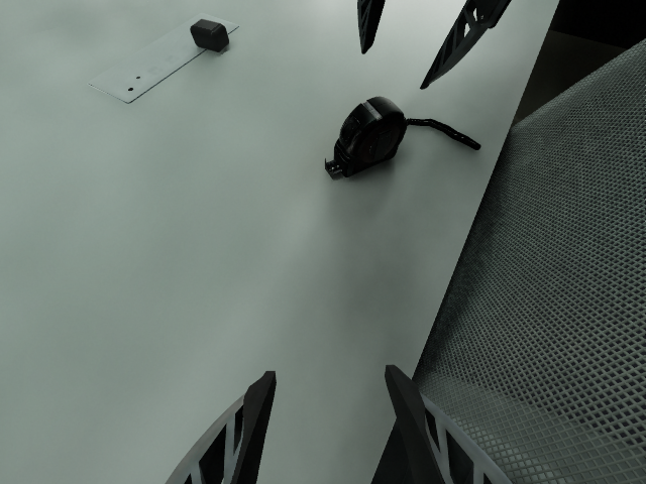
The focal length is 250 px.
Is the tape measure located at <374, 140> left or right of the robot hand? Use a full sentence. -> To reach the tape measure, the hand has to go right.
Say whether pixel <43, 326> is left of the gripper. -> Yes
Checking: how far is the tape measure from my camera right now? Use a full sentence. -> The range from the camera to the tape measure is 308 mm.
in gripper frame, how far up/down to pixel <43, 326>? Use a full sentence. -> The gripper's vertical error to pixel <43, 326>, expressed in its own frame, is 87 mm down.
